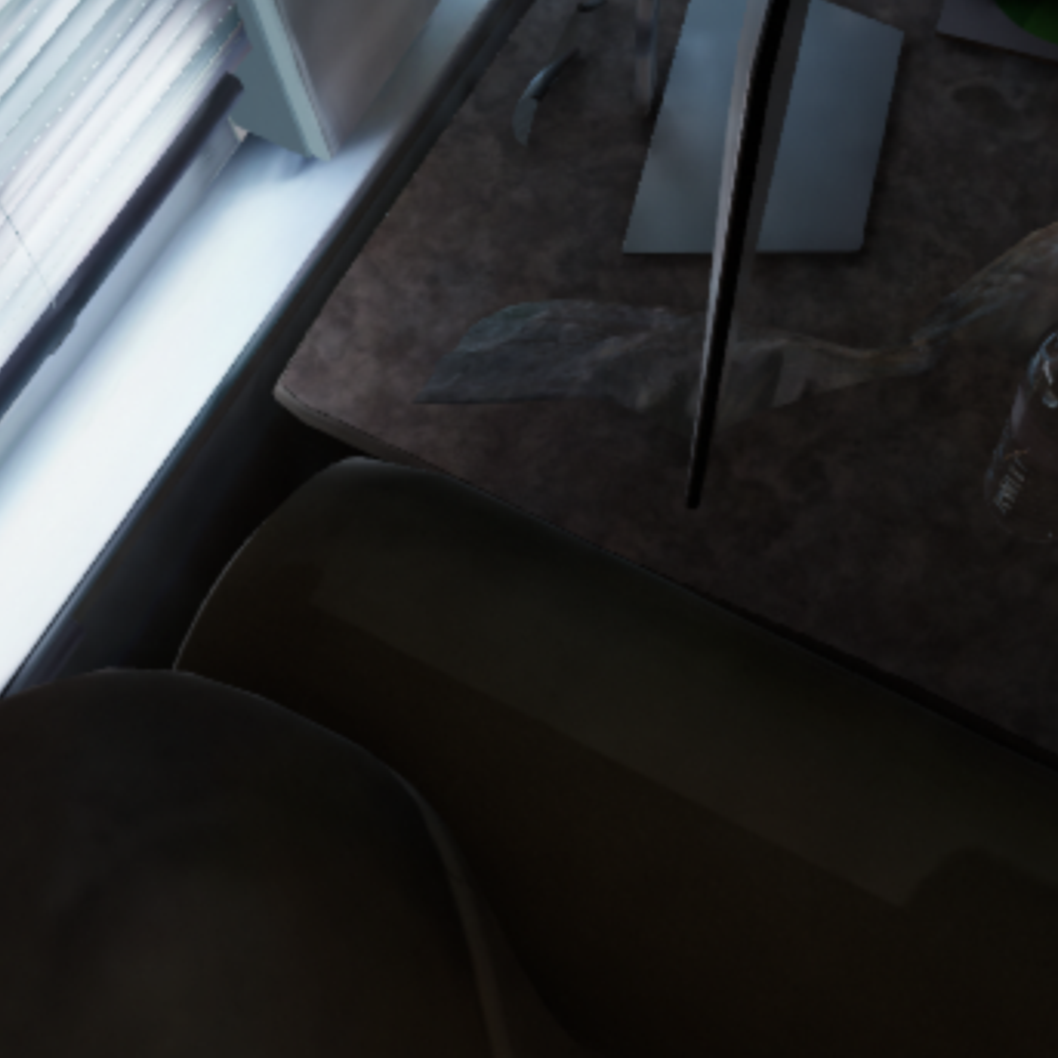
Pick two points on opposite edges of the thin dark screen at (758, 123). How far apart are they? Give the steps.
Actual size ≈ 14.0 cm
Opposite edges: (663, 98), (878, 156)
Apparent size = sqrt((878 - 663)^2 + (156 - 98)^2) = 223 px
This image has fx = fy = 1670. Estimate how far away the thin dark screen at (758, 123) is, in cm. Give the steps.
Depth = focal length * actual size / apparent size = 1670 * 14.0 / 223 = 104.8 cm
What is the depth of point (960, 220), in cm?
102.6
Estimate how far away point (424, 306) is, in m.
0.997
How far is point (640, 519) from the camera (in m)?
0.944
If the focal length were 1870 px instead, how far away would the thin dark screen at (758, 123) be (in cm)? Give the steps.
Depth = focal length * actual size / apparent size = 1870 * 14.0 / 223 = 117.4 cm
